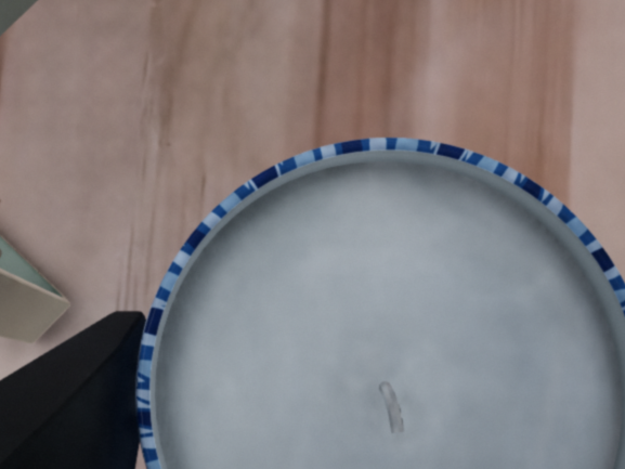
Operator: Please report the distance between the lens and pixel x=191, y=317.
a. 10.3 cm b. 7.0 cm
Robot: a. 10.3 cm
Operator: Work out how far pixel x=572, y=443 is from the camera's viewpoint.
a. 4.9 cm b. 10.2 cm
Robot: b. 10.2 cm
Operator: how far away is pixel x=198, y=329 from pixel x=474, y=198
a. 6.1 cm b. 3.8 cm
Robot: b. 3.8 cm
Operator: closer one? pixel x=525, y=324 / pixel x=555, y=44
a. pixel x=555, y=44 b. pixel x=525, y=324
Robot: b. pixel x=525, y=324
